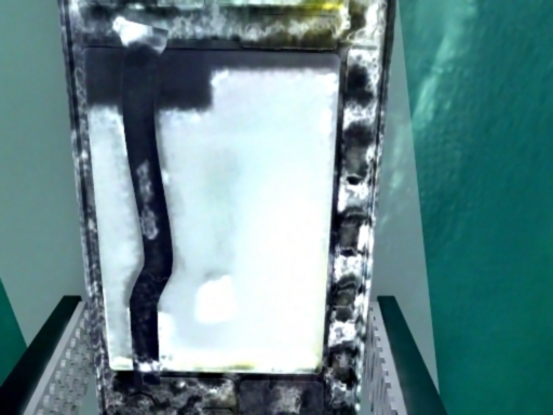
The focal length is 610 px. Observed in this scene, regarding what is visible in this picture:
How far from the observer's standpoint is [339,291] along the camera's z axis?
162mm

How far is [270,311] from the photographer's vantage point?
6.38 inches

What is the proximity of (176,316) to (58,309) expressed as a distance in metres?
0.031

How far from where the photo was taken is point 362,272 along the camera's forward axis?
0.529ft

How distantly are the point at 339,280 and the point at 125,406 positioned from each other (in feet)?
0.238

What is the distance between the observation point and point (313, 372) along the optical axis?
6.66 inches

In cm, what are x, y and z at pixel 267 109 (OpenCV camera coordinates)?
(-0.2, -2.3, 14.3)

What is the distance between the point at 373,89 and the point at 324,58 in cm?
1.4

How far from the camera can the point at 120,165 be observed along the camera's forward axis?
0.484ft

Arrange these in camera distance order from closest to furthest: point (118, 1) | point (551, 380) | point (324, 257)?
point (118, 1) → point (324, 257) → point (551, 380)

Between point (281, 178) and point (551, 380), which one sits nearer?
point (281, 178)

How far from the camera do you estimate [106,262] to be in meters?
0.157

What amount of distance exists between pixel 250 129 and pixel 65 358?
0.072 meters

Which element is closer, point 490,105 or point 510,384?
point 490,105

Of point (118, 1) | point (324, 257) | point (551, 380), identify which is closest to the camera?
point (118, 1)

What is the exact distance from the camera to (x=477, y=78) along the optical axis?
0.155 metres

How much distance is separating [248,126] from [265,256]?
3.4 cm

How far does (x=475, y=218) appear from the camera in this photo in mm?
169

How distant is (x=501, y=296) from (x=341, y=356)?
0.051 m

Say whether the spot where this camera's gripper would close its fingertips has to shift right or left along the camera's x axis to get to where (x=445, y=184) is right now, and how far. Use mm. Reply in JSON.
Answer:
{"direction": "right", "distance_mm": 59}

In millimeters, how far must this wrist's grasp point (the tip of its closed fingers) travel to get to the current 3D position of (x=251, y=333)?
17

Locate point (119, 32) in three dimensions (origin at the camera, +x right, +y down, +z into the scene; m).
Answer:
(-0.036, -0.040, 0.138)

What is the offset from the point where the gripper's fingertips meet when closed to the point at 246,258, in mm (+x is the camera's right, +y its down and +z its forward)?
(5, -18, -23)

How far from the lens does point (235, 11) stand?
0.448ft

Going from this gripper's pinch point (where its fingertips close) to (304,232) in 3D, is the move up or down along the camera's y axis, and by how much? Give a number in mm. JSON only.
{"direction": "up", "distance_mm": 24}

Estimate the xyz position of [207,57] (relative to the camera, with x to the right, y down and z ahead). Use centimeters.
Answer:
(-1.6, -3.4, 13.8)

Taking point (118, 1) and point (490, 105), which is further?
point (490, 105)
